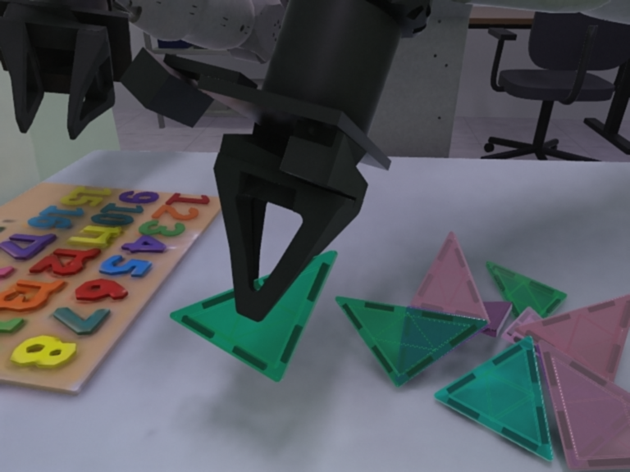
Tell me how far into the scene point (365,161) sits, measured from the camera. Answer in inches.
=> 10.4 inches
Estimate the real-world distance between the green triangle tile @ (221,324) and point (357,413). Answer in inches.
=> 4.3 inches
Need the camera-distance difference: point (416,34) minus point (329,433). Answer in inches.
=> -1.9 inches
